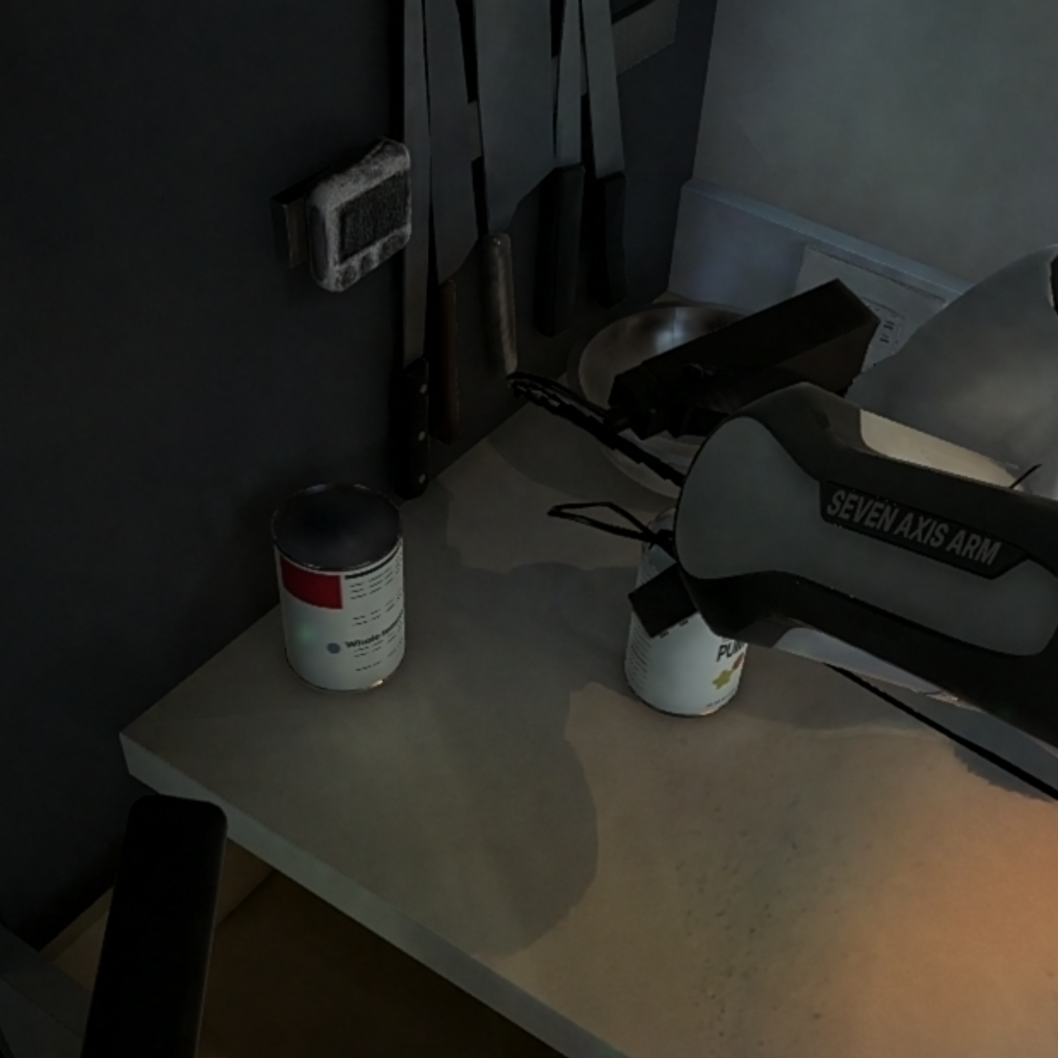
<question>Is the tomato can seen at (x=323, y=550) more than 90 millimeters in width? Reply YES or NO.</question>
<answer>NO</answer>
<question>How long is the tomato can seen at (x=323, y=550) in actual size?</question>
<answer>About 130 millimeters</answer>
